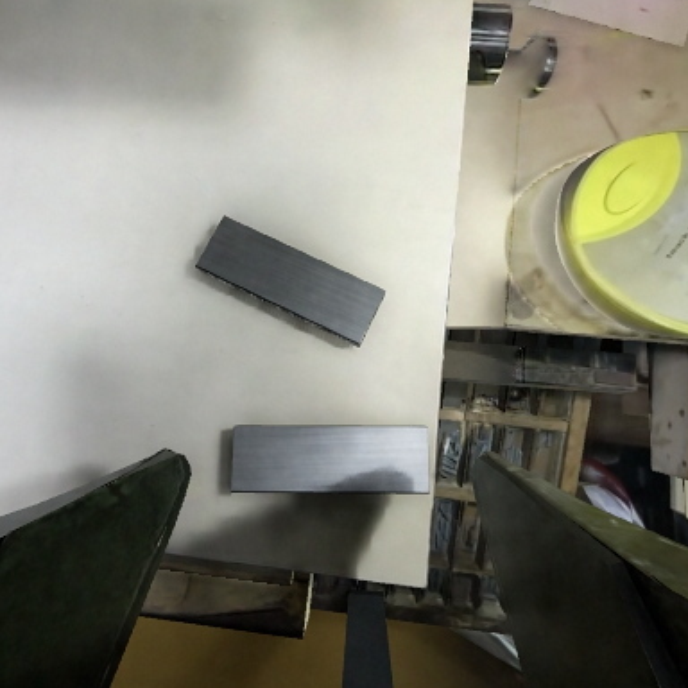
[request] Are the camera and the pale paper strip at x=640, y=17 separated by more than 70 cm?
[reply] no
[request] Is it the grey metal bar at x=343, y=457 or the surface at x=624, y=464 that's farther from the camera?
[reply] the surface at x=624, y=464
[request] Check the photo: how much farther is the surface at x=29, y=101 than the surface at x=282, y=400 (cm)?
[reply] 2.6 cm
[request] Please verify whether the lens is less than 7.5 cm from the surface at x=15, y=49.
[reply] no
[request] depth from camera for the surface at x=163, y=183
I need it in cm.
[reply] 16.1 cm
